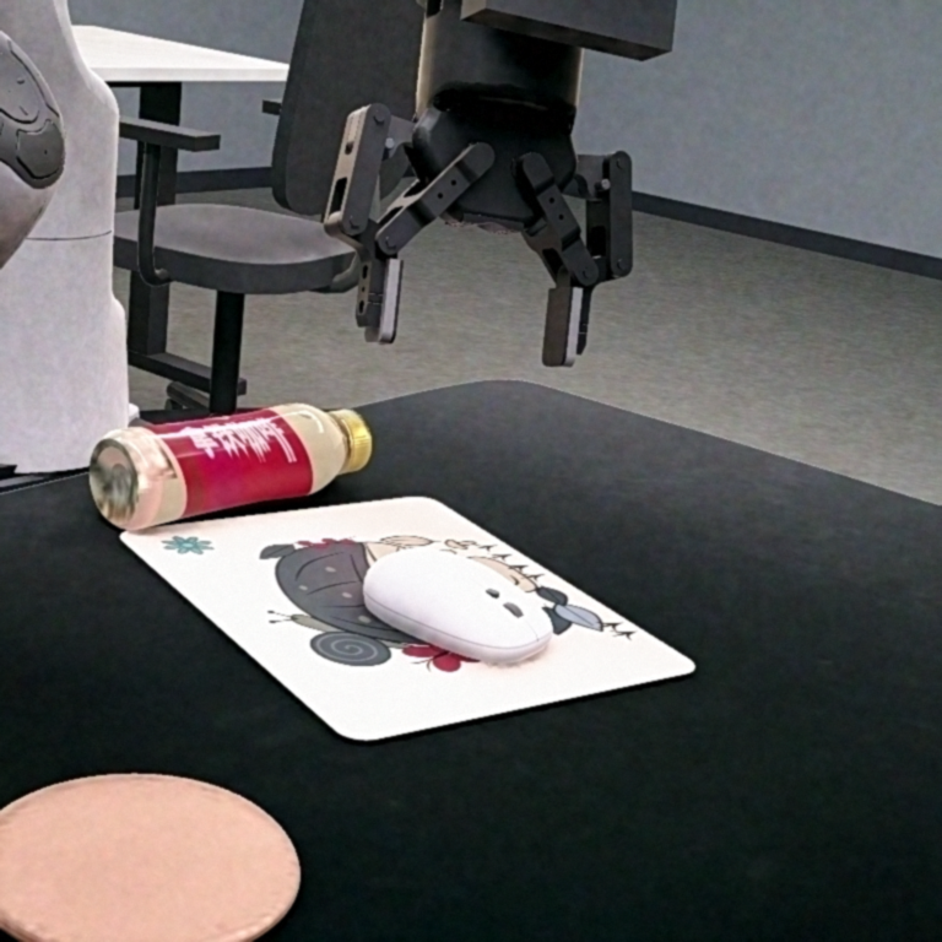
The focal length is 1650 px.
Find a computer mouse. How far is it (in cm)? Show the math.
Location: (417, 585)
Opposite edges: (369, 569), (549, 641)
Size in the image = sqrt((549 - 369)**2 + (641 - 569)**2) = 194 px
Actual size ~ 10.0 cm
Distance = focal length * actual size / size in the image = 1650 * 10.0 / 194 = 85.1 cm
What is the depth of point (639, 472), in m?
1.139
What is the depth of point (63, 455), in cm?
100.3
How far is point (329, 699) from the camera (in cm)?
75.1
